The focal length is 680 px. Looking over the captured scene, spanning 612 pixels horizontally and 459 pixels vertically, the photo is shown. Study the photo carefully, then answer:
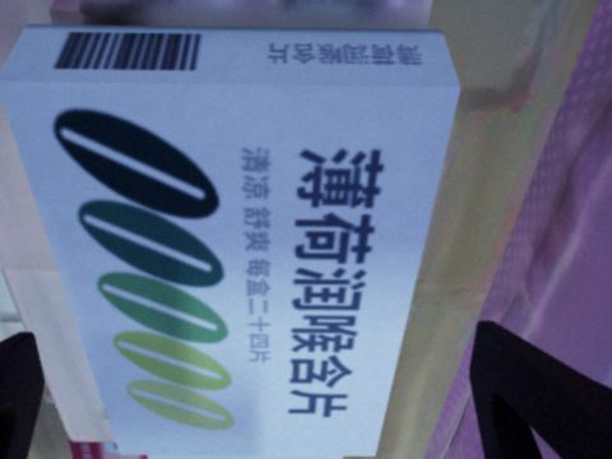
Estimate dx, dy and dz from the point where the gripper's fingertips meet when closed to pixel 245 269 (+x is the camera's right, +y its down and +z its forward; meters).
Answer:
(-0.003, -0.016, 0.009)

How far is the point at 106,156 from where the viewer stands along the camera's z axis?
123mm

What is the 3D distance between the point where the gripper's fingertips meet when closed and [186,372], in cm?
4.4

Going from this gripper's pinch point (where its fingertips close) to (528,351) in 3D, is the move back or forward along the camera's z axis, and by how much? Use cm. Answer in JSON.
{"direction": "back", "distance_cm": 2.3}

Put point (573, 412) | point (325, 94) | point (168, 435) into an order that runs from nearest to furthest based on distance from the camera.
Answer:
point (573, 412)
point (325, 94)
point (168, 435)

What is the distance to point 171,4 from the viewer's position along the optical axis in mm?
124

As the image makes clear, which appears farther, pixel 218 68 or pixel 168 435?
pixel 168 435

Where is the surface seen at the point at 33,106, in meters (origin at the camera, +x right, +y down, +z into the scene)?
(-0.047, -0.021, 0.115)

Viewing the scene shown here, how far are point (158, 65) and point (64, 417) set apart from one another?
27.6 cm

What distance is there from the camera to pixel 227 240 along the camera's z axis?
14.0 cm

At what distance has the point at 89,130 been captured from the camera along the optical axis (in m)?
0.119

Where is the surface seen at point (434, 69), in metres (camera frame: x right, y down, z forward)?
(0.022, -0.028, 0.118)

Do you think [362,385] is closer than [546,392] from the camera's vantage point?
No

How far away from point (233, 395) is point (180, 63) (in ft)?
0.322

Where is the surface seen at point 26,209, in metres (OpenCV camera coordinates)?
(-0.101, -0.007, 0.240)

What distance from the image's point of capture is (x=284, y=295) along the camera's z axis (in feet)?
0.500

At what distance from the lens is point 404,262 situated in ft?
0.477

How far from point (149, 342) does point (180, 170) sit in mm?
56

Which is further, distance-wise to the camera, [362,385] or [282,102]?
[362,385]

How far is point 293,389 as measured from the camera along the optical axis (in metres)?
0.180

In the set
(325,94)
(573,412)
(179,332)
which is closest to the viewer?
(573,412)

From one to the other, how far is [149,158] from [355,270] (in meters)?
0.051

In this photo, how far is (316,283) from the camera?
0.150m

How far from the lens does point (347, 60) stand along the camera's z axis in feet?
0.392

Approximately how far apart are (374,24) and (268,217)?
0.042m

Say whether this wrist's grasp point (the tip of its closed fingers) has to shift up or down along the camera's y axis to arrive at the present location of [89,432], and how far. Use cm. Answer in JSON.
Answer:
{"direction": "down", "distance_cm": 8.2}

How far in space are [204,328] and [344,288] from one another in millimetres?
36
